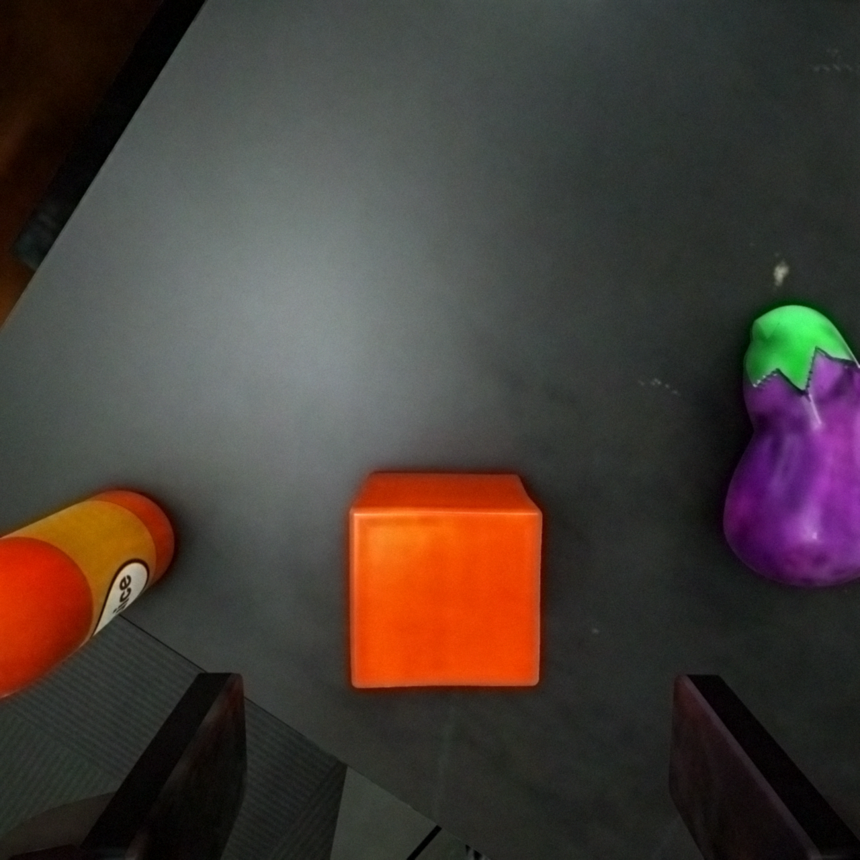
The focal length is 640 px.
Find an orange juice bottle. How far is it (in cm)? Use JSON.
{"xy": [48, 617], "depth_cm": 13.6}
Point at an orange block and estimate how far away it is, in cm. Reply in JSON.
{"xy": [467, 537], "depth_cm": 15.5}
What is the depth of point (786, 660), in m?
0.21
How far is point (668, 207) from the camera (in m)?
0.19
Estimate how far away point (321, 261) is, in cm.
19.1
